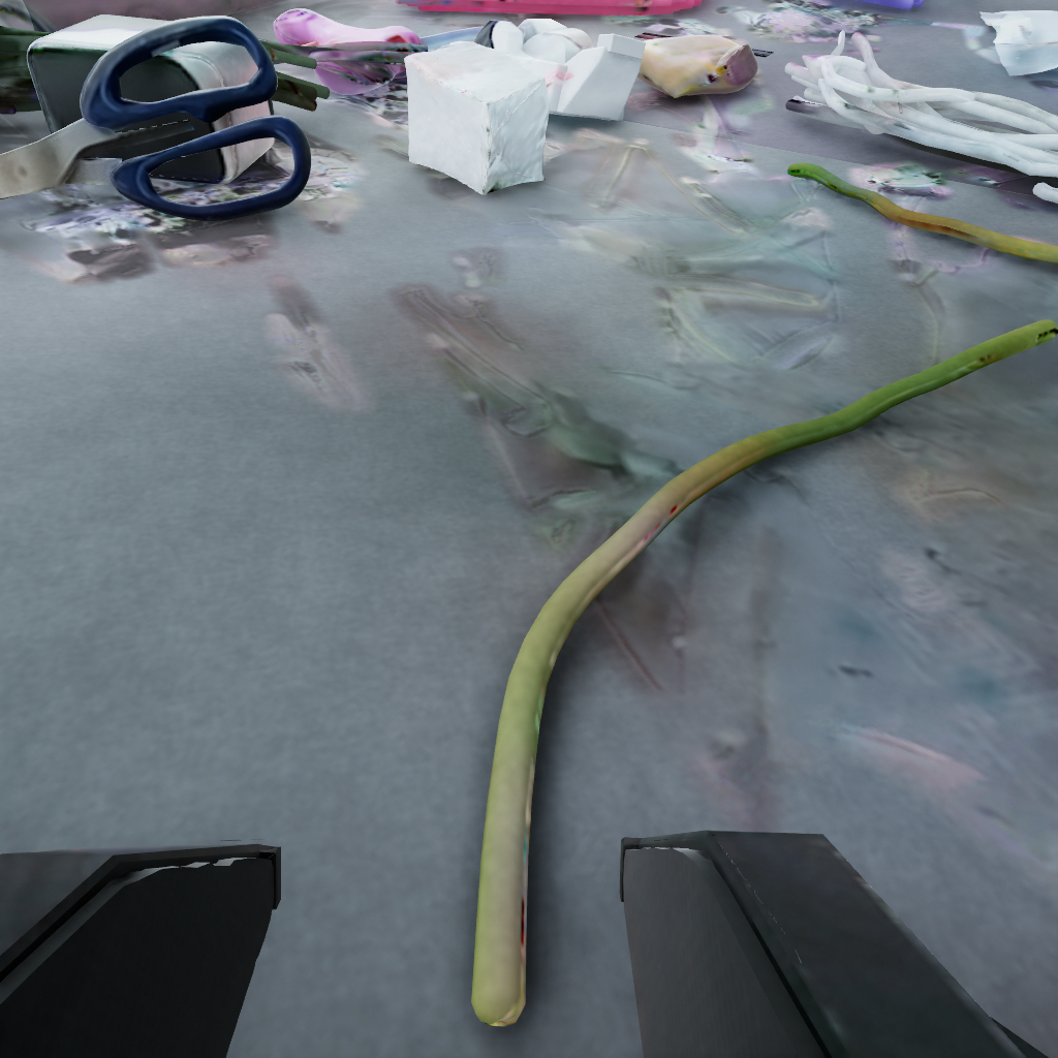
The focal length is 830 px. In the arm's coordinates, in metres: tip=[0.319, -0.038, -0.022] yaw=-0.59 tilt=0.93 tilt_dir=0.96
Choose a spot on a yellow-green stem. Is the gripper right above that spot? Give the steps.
Yellow-green stem: pixel (492, 978)
Spot straight below the gripper: (470, 1056)
Offset right in the image: about 0.003 m
Offset up in the image: about 0.007 m
Image right, in the arm's axes = (cos(yaw), sin(yaw)) = (cos(-0.59), sin(-0.59)) = (0.831, -0.556)
Image up, in the arm's axes = (-sin(yaw), cos(yaw)) = (0.556, 0.831)
Move = offset right * image right + offset up * image up = 0.003 * (0.831, -0.556) + 0.007 * (0.556, 0.831) = (0.006, 0.004) m
New position = tip + move = (0.319, -0.038) + (0.006, 0.004) = (0.325, -0.034) m
Distance to move = sqrt(0.006^2 + 0.004^2) = 0.007 m
Lined up (within 0.02 m)? 0.007 < 0.02, so yes
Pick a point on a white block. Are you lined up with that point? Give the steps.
White block: pixel (475, 122)
Spot straight below the gripper: (470, 1056)
Offset right in the image: about -0.017 m
Offset up in the image: about 0.349 m
Image right, in the arm's axes = (cos(yaw), sin(yaw)) = (cos(-0.59), sin(-0.59)) = (0.831, -0.556)
Image up, in the arm's axes = (-sin(yaw), cos(yaw)) = (0.556, 0.831)
Move = offset right * image right + offset up * image up = -0.017 * (0.831, -0.556) + 0.349 * (0.556, 0.831) = (0.180, 0.299) m
New position = tip + move = (0.319, -0.038) + (0.180, 0.299) = (0.499, 0.261) m
Distance to move = sqrt(0.180^2 + 0.299^2) = 0.349 m
Lined up (within 0.02 m)? 0.349 >= 0.02, so no
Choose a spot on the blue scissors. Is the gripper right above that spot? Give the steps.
Blue scissors: pixel (109, 107)
Spot straight below the gripper: (470, 1056)
Offset right in the image: about -0.158 m
Offset up in the image: about 0.315 m
Image right, in the arm's axes = (cos(yaw), sin(yaw)) = (cos(-0.59), sin(-0.59)) = (0.831, -0.556)
Image up, in the arm's axes = (-sin(yaw), cos(yaw)) = (0.556, 0.831)
Move = offset right * image right + offset up * image up = -0.158 * (0.831, -0.556) + 0.315 * (0.556, 0.831) = (0.044, 0.350) m
New position = tip + move = (0.319, -0.038) + (0.044, 0.350) = (0.363, 0.312) m
Distance to move = sqrt(0.044^2 + 0.350^2) = 0.353 m
Lined up (within 0.02 m)? 0.353 >= 0.02, so no
